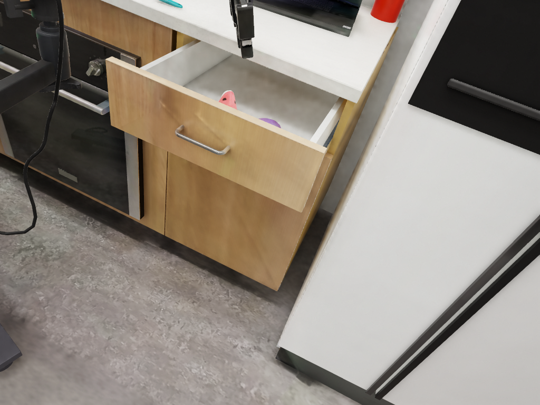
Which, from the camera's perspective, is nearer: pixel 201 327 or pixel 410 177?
pixel 410 177

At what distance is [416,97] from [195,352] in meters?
1.002

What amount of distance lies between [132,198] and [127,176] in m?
0.086

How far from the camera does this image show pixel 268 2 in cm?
99.4

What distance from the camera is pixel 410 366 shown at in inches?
37.49

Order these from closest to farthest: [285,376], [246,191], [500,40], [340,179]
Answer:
[500,40]
[246,191]
[285,376]
[340,179]

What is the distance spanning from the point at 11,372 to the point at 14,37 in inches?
36.56

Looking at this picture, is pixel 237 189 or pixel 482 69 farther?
pixel 237 189

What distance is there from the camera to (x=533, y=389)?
2.788 feet

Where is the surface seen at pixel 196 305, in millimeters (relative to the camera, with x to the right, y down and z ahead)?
(-256, 356, 1325)

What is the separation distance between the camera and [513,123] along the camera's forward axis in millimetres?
555

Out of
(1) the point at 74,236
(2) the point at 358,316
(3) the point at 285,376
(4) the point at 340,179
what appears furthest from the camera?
(4) the point at 340,179

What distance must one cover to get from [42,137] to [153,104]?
761 millimetres

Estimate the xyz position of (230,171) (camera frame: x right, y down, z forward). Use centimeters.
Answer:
(-7.8, -6.1, 75.9)

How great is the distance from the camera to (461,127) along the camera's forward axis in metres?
0.587

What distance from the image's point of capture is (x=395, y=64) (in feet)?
4.310

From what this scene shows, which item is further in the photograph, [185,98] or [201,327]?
[201,327]

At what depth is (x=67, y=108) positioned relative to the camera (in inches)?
44.96

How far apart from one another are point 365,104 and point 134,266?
1042 mm

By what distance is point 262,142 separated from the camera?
27.09 inches

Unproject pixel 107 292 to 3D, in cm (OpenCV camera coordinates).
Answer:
(-54.8, 30.4, 128.7)

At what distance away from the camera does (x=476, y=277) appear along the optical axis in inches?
28.96

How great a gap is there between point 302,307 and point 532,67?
2.341 ft
